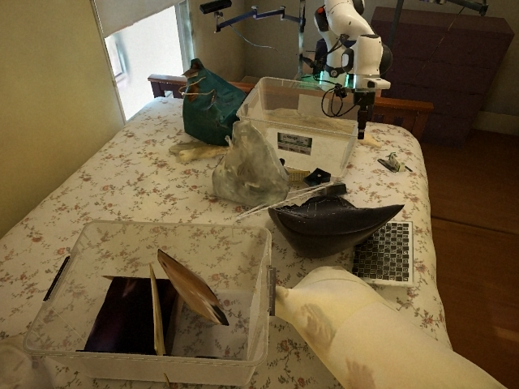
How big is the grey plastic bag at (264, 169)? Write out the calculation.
Physical size ≈ 27.2 cm
Edges: (223, 155), (288, 177)
Size in pixels = √((288 − 223)² + (177 − 155)²) = 69 px
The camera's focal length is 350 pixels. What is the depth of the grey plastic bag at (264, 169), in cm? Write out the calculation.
Depth = focal length × physical size / size in pixels = 350 × 27.2 / 69 = 138.0 cm
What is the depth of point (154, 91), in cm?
216.6
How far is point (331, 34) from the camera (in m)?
1.845
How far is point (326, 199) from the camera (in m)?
1.372
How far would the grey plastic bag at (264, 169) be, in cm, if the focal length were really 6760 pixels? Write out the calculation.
Depth = focal length × physical size / size in pixels = 6760 × 27.2 / 69 = 2664.8 cm
